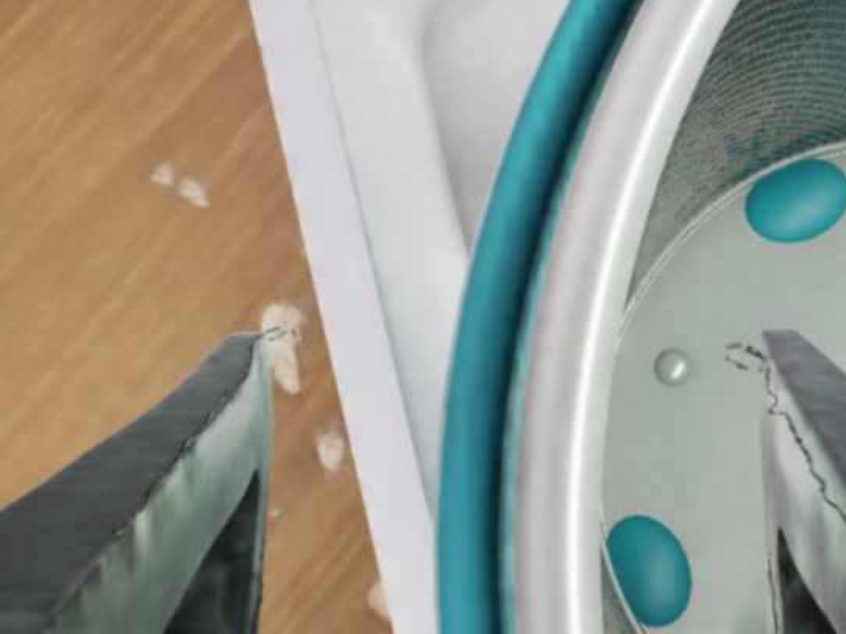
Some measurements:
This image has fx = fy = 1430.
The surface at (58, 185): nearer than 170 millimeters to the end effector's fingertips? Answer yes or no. no
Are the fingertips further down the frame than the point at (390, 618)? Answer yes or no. no
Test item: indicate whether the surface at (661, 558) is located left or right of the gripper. right
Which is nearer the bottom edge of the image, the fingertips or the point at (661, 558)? the point at (661, 558)
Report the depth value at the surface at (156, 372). approximately 428 millimeters
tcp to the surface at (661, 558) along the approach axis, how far approximately 188 millimeters
